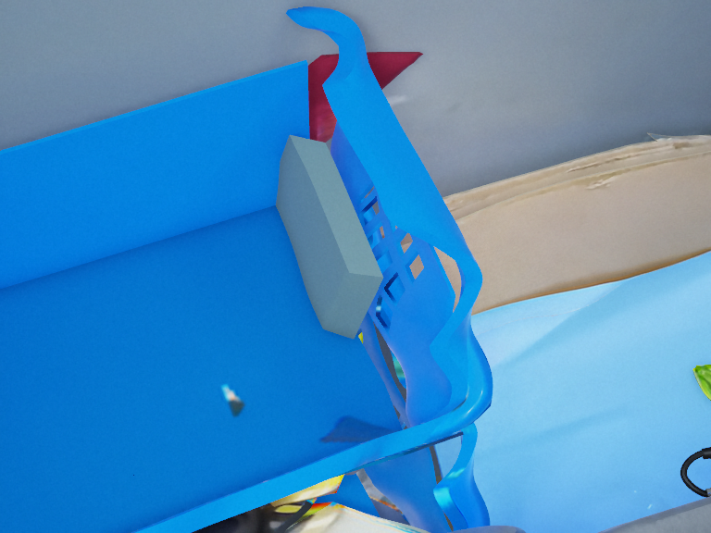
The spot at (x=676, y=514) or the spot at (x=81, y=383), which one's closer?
The spot at (x=676, y=514).
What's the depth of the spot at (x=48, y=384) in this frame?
174 centimeters.
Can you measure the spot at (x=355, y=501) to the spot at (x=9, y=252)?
42 centimeters.
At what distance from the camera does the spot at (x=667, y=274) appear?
212 centimeters.
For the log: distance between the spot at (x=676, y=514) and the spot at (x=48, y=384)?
56 centimeters.
